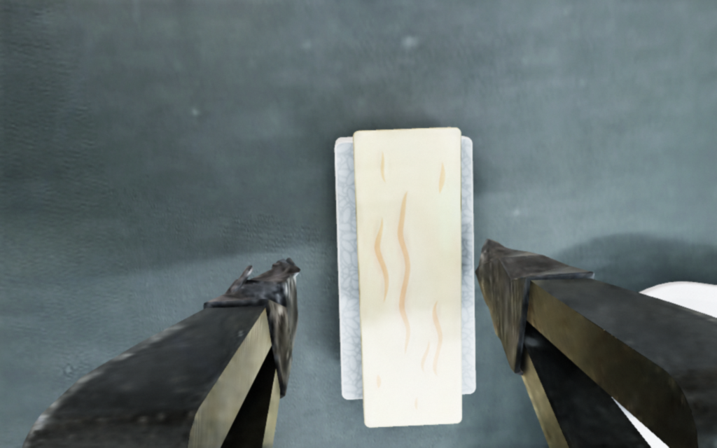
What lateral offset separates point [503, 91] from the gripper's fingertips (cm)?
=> right by 3.6 centimeters
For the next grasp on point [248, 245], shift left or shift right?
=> left
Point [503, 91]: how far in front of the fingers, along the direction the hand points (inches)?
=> 1.8 inches
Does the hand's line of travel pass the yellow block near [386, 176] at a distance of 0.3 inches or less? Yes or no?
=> no
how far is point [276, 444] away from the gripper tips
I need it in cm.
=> 8.0 centimeters
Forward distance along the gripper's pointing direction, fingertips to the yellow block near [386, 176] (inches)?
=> 0.3 inches
